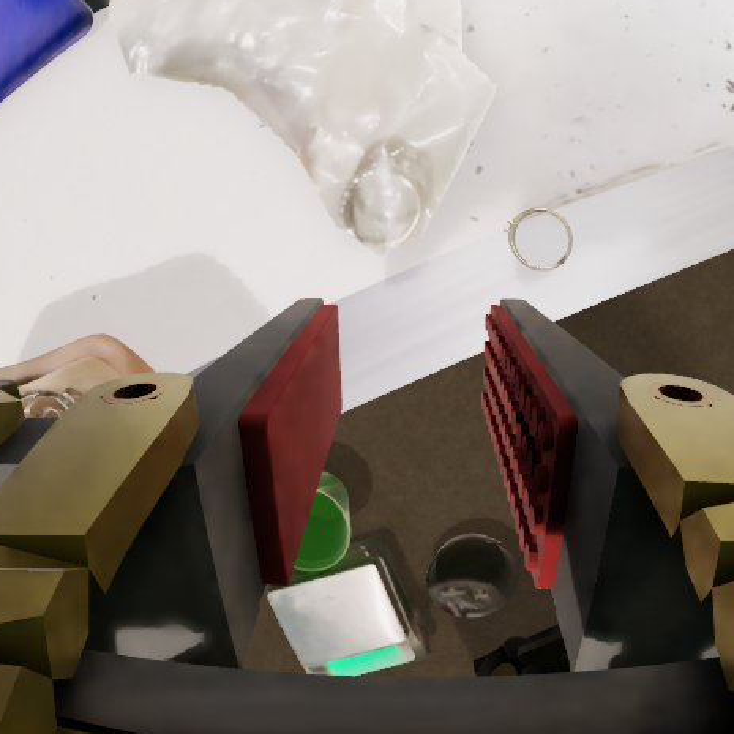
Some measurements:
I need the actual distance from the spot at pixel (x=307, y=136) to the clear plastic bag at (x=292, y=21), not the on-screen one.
Approximately 37 mm.
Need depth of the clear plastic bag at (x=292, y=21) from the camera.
Estimated at 148 mm.
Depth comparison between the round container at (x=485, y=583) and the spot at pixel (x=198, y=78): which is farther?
The round container at (x=485, y=583) is the farther one.
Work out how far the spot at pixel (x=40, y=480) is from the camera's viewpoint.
About 32 mm from the camera.
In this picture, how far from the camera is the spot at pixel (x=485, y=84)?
The spot at pixel (x=485, y=84) sits about 149 mm away.
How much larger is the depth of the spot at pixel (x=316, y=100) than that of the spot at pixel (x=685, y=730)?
That's about 133 mm.
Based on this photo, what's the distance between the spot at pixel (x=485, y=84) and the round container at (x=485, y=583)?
544 mm
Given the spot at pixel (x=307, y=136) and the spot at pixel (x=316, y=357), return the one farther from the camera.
Farther: the spot at pixel (x=307, y=136)
